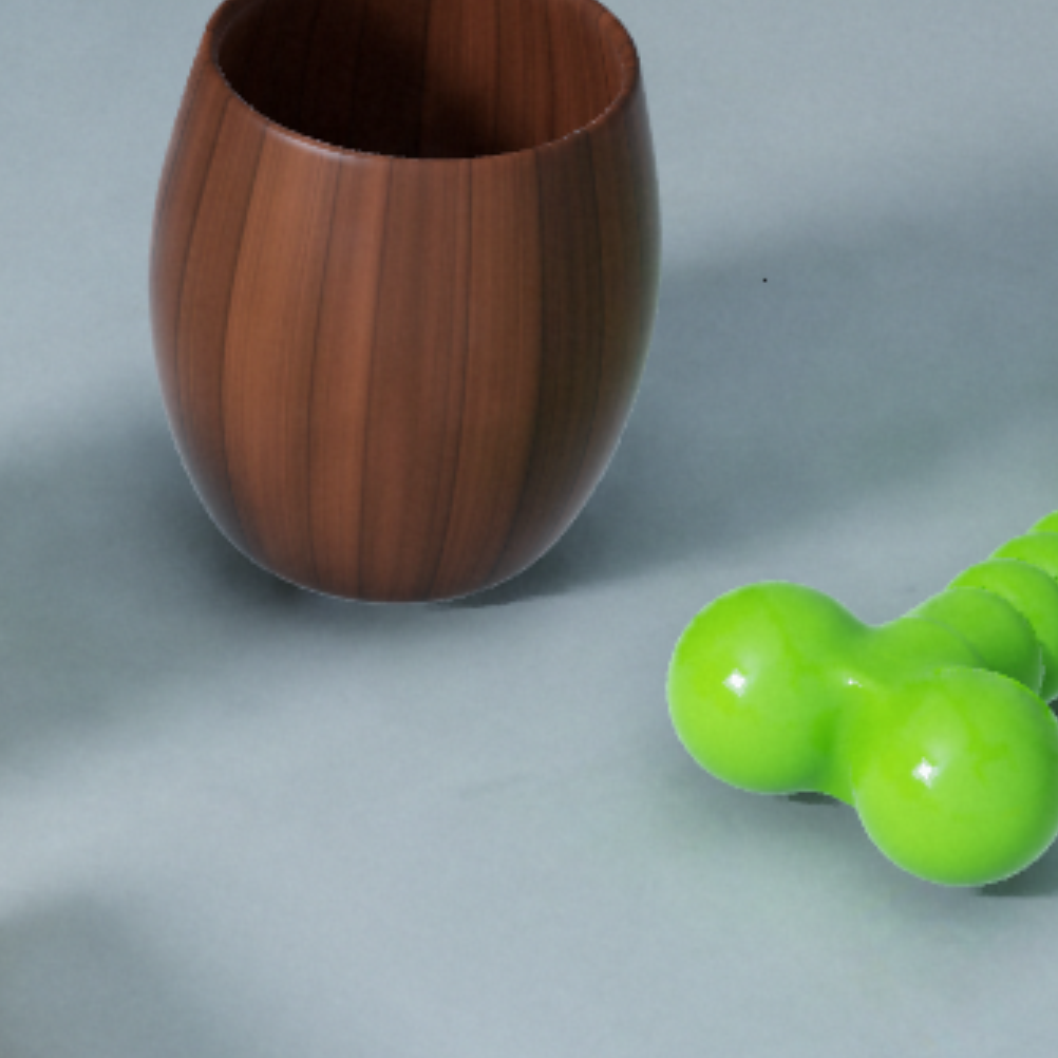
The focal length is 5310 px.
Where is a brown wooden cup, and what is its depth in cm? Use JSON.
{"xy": [486, 178], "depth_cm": 74.5}
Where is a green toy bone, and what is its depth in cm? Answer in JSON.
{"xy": [939, 704], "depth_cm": 73.3}
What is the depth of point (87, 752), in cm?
77.2
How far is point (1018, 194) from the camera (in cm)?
89.6
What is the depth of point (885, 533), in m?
0.817
